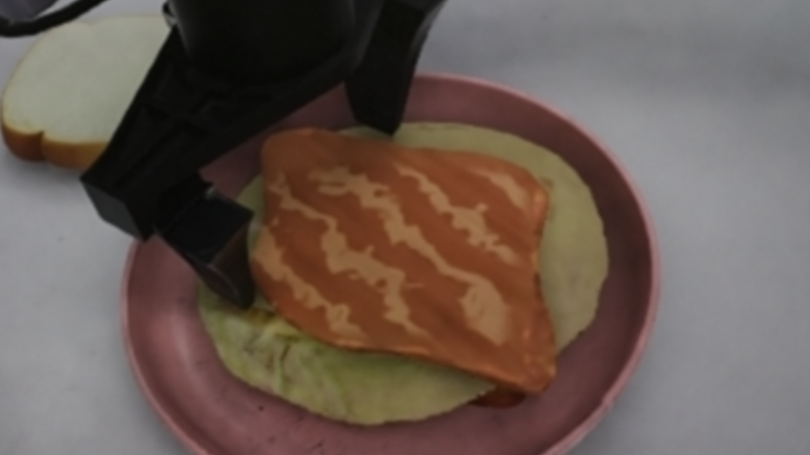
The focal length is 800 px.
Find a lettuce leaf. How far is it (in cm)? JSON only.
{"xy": [255, 357], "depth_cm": 31.2}
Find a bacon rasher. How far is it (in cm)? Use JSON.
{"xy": [345, 249], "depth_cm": 32.5}
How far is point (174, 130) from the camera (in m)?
0.246
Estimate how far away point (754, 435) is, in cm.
28.3
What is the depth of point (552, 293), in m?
0.302
